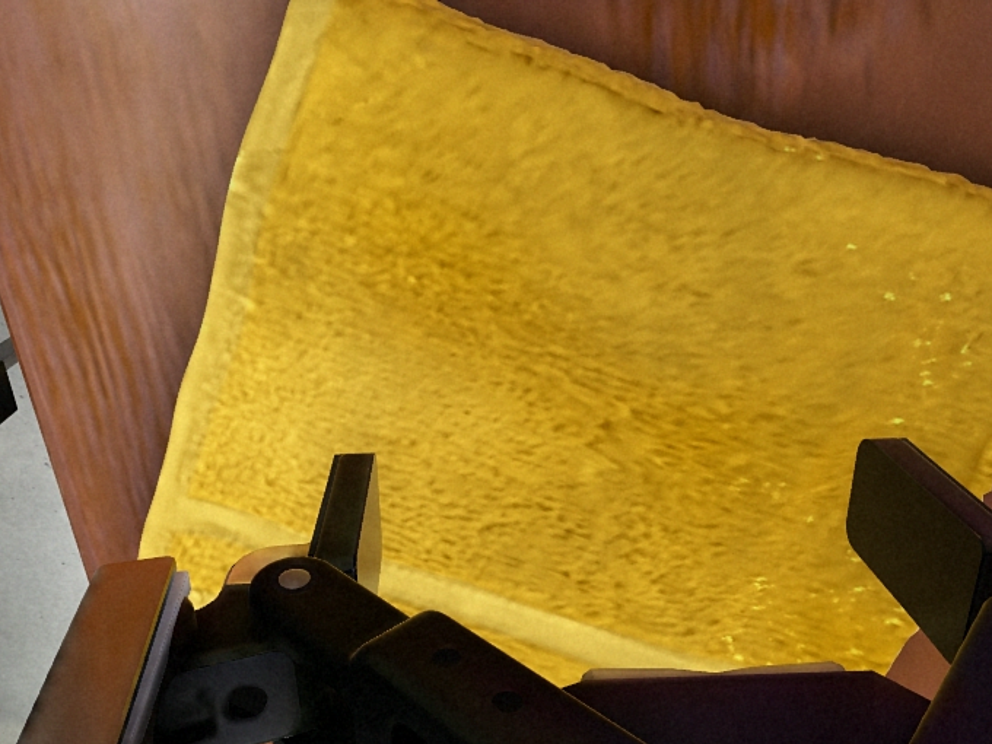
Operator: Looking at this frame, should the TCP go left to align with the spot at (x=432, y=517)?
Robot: Yes
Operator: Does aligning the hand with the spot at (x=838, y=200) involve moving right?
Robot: Yes
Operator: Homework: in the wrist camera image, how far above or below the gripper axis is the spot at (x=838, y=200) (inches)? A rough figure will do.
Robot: 2 in up
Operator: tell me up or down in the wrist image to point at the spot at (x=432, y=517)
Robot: Down
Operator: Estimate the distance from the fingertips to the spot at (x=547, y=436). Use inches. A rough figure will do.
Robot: 1 in
